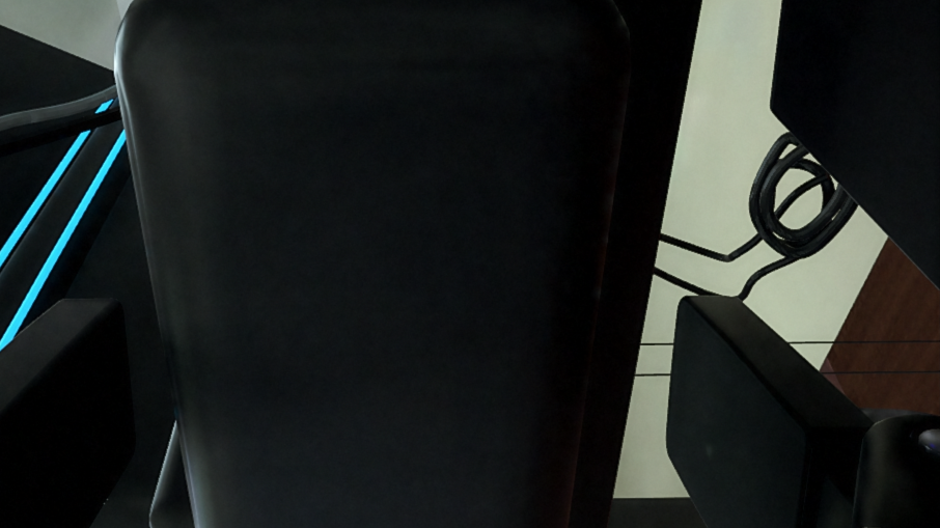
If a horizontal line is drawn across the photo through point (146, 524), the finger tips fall above it.
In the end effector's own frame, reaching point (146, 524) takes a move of 2.8 inches left, 3.7 inches down and 4.2 inches forward.
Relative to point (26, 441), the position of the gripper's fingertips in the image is higher.
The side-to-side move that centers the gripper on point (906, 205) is 5.0 inches right.
